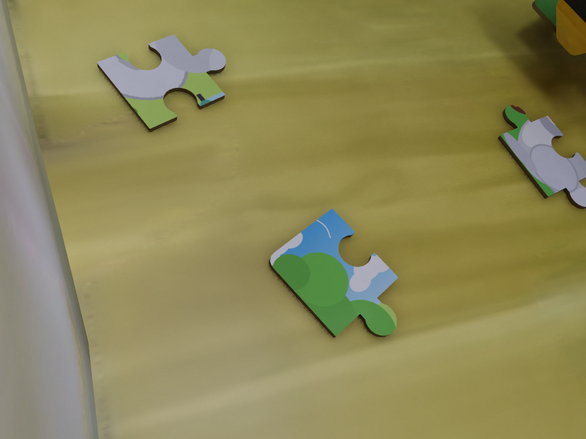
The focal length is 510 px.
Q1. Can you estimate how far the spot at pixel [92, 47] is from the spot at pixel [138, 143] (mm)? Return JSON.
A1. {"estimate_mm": 57}

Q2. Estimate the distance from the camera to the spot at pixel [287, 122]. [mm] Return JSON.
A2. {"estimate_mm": 247}

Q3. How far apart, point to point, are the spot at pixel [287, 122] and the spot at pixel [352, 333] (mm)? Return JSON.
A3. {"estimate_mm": 106}

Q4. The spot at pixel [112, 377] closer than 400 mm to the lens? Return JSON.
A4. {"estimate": true}

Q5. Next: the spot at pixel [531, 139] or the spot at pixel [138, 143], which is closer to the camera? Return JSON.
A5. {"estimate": "spot at pixel [138, 143]"}

